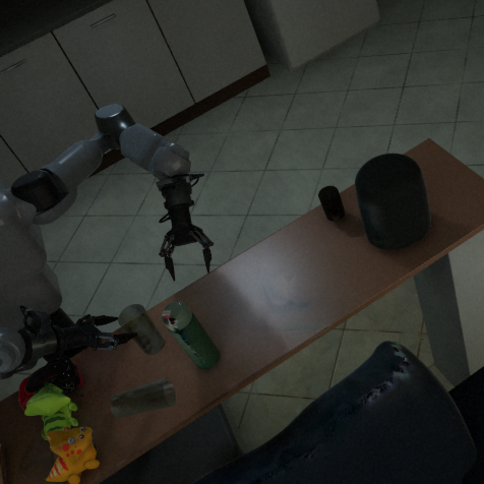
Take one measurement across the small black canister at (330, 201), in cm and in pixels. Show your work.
Actual size ~ 10.3 cm
Endpoints: (325, 186), (338, 219)
Size in pixels = sqrt((338 - 325)**2 + (219 - 186)**2) = 35 px
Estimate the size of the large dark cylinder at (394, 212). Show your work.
Actual size ~ 25.1 cm
Endpoints: (383, 154), (402, 247)
Size in pixels = sqrt((402 - 383)**2 + (247 - 154)**2) = 95 px
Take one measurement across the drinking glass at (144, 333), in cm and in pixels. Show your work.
Actual size ~ 14.4 cm
Endpoints: (125, 308), (158, 351)
Size in pixels = sqrt((158 - 125)**2 + (351 - 308)**2) = 54 px
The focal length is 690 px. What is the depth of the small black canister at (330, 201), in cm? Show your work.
Depth = focal length * actual size / size in pixels = 690 * 10.3 / 35 = 203.1 cm
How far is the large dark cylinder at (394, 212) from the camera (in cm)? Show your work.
Depth = focal length * actual size / size in pixels = 690 * 25.1 / 95 = 182.3 cm
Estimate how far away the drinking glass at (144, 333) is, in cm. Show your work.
Depth = focal length * actual size / size in pixels = 690 * 14.4 / 54 = 184.0 cm
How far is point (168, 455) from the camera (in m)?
2.380
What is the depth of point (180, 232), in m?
1.714
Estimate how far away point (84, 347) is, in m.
2.074
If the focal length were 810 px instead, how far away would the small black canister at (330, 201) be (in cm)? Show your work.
Depth = focal length * actual size / size in pixels = 810 * 10.3 / 35 = 238.4 cm
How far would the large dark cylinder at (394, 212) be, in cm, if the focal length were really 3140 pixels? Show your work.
Depth = focal length * actual size / size in pixels = 3140 * 25.1 / 95 = 829.6 cm
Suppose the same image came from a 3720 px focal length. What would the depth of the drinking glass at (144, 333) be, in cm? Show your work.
Depth = focal length * actual size / size in pixels = 3720 * 14.4 / 54 = 992.0 cm
